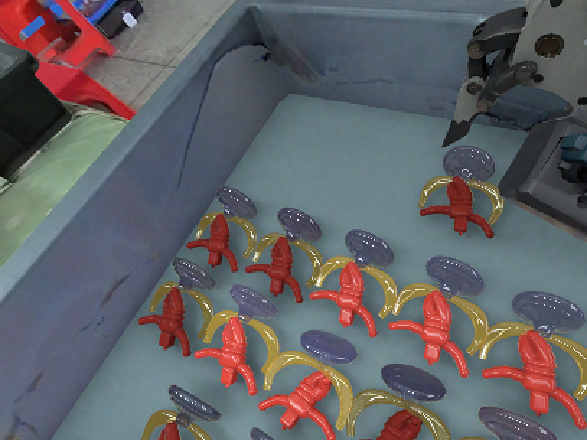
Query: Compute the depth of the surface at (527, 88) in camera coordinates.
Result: 276 millimeters
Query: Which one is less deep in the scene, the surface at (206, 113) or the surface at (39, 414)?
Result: the surface at (39, 414)
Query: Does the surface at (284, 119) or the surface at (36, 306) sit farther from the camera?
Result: the surface at (284, 119)
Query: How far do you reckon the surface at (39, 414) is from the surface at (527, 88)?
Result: 408 millimeters
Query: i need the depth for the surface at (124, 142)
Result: 290 millimeters
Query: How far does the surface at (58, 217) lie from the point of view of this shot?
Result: 269 millimeters
